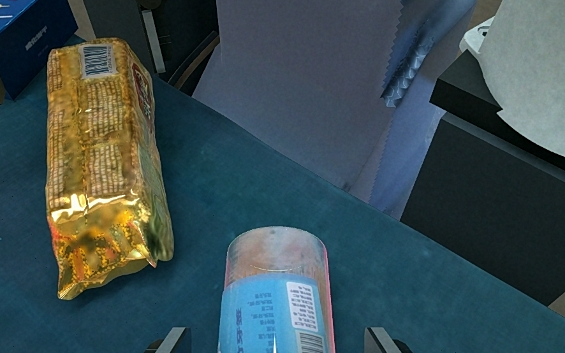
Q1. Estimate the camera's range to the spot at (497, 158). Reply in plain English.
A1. Roughly 328 mm from the viewpoint.

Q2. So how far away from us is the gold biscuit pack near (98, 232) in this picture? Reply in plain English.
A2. I'd say 226 mm.

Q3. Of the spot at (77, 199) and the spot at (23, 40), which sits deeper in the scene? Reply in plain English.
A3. The spot at (23, 40) is the more distant one.

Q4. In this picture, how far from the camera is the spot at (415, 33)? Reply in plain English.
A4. It's 488 mm away.

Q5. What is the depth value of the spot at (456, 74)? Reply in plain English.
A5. Estimated at 335 mm.

